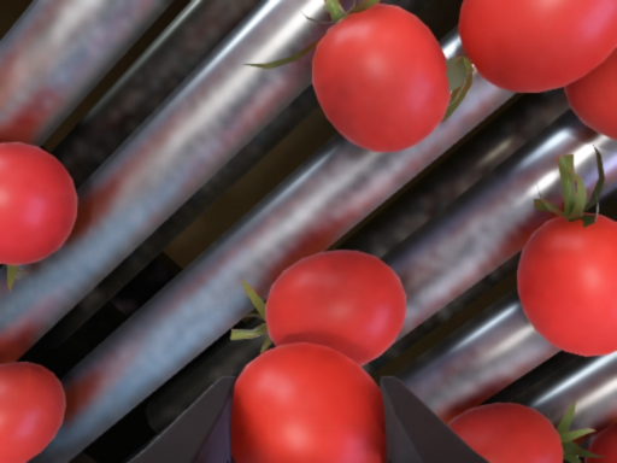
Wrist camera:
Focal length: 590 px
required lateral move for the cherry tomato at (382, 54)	right
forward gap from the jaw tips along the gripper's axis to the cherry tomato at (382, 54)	17 millimetres
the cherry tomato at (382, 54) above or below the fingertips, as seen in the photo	above
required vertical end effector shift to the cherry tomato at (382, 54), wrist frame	60 millimetres up
